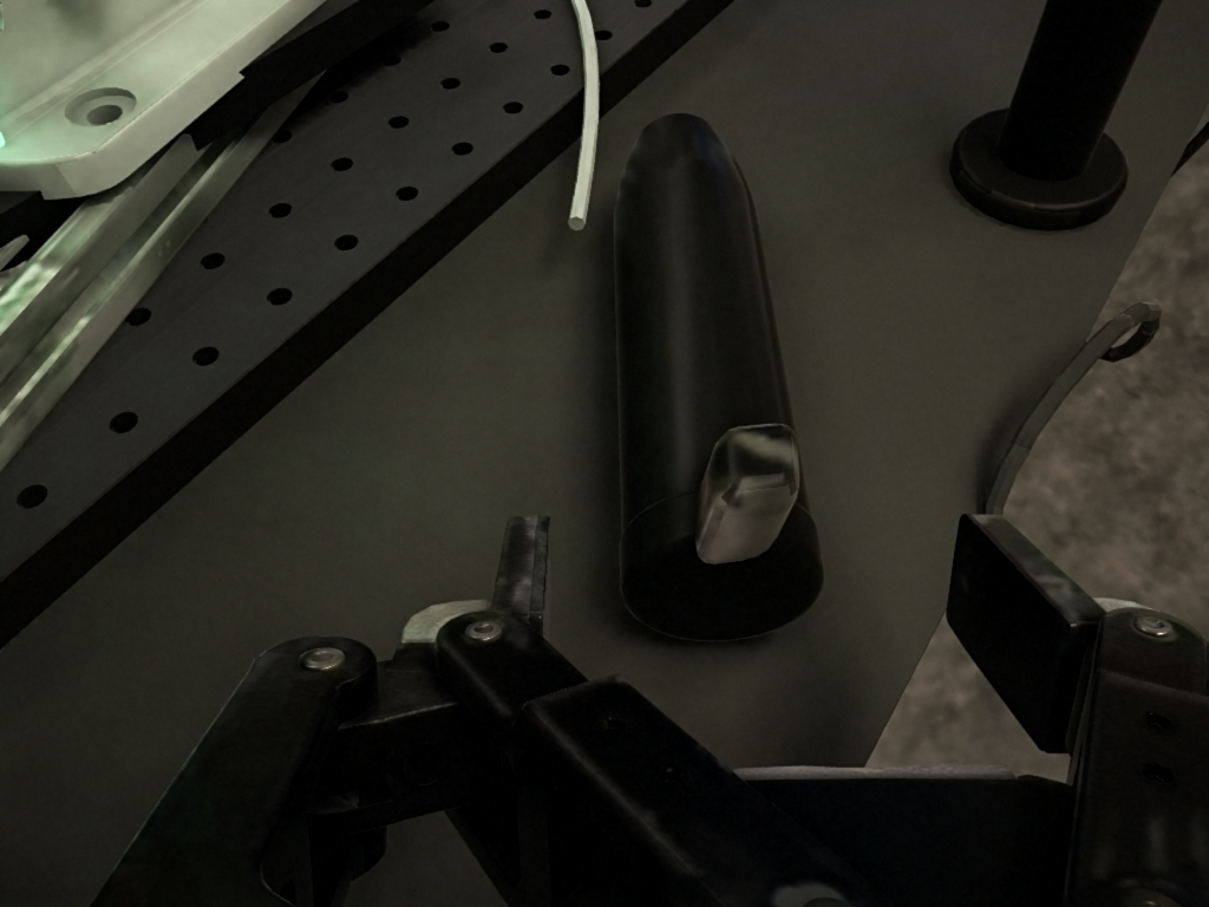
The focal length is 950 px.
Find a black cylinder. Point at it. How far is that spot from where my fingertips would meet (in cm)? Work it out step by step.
Where the fingertips would meet: pixel (741, 552), depth: about 17.2 cm
Black cylinder: pixel (684, 351), depth: about 20.4 cm
Ahead = object depth - fingertip depth = 20.4 - 17.2 = 3.2 cm
Right of the fingertips: about -0.8 cm
Down from the fingertips: about -4.0 cm
Straight-line distance = sqrt(ahead^2 + right^2 + down^2) = sqrt(3.2^2 + (-0.8)^2 + (-4.0)^2) = 5.2 cm
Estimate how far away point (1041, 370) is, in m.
0.251
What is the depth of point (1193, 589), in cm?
123.7
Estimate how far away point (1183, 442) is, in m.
1.388
